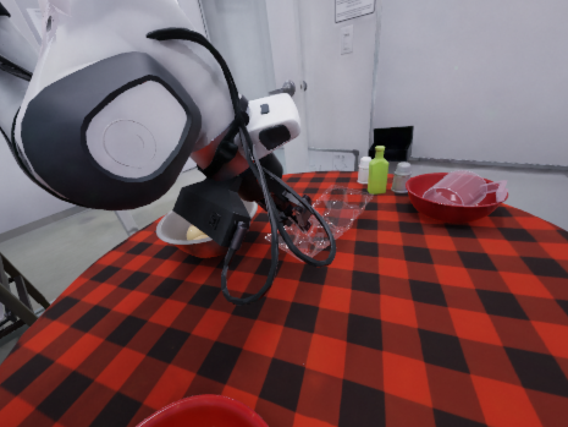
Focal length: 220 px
From where the picture was taken, the red bowl at [424, 182] is about 51.6cm away.
The distance separating the point at [357, 26] and the red bowl at [424, 182] is roughly 108.3cm.
Of the pair the green bottle at [373, 187] and the point at [181, 113], the one farther out is the green bottle at [373, 187].
